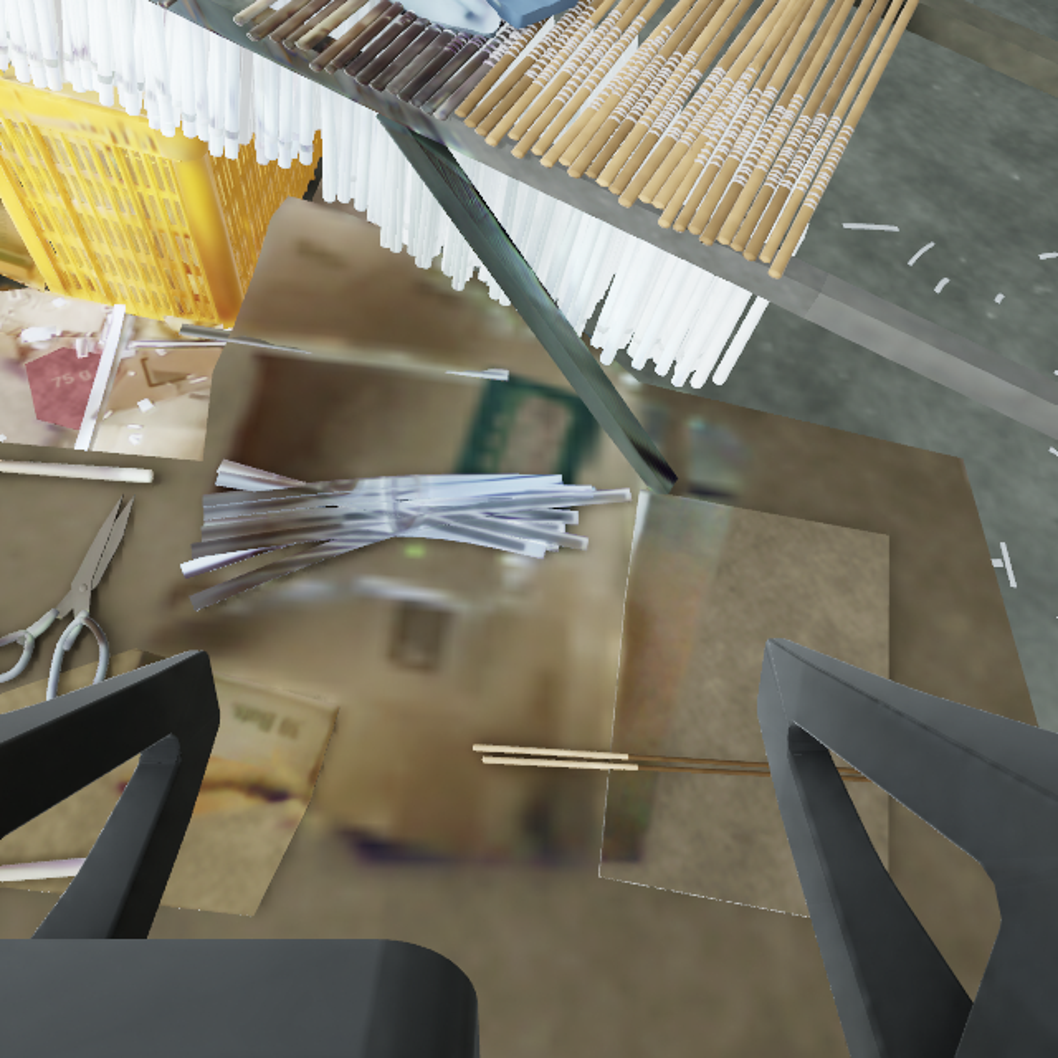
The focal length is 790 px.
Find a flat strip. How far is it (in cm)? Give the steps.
Location: (419, 480)
Edge pixels: (203, 497), (561, 475)
Size in the image = sqrt((561 - 203)^2 + (497 - 475)^2) = 359 px
True size ≈ 33.4 cm
Distance from the camera = focal length * true size / size in the image = 790 * 33.4 / 359 = 73.5 cm
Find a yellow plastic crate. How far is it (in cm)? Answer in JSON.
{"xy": [223, 271], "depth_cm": 111.2}
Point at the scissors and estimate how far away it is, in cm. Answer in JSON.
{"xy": [100, 559], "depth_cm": 67.2}
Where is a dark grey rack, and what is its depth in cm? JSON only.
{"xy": [946, 366], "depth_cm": 54.5}
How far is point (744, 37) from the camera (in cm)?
67.1
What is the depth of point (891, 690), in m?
0.09
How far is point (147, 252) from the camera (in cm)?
110.8
